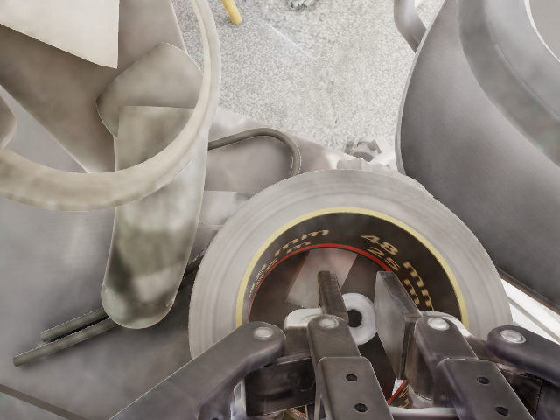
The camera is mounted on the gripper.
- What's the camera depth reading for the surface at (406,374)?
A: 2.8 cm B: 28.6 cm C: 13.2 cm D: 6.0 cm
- C
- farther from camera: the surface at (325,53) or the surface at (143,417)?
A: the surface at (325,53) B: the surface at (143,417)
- A
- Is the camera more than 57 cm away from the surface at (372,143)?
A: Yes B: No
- A
